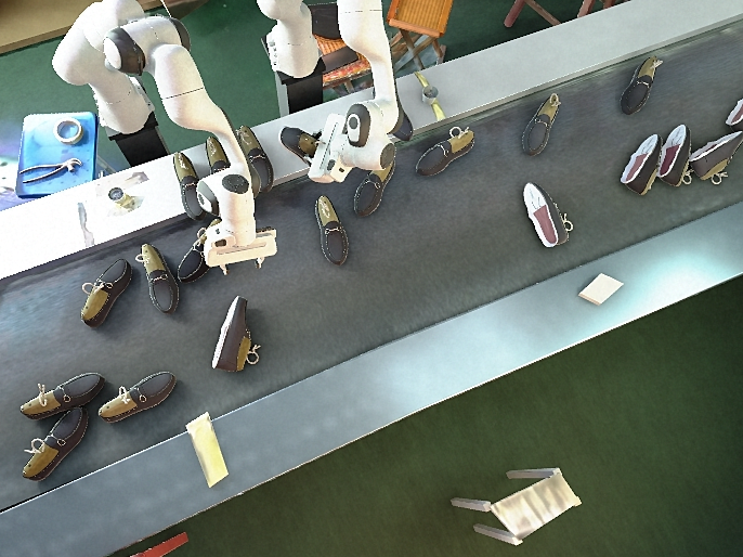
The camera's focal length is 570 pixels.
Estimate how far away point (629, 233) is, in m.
1.943
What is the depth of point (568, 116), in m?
2.069
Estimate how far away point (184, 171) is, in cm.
181.5
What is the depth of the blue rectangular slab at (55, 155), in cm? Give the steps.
Actual size ≈ 26.5 cm
Edges: (19, 155), (97, 155)
Size in pixels = 97 - 19 = 78 px
Distance from the camera = focal length * actual size / size in pixels = 570 * 26.5 / 78 = 193.7 cm
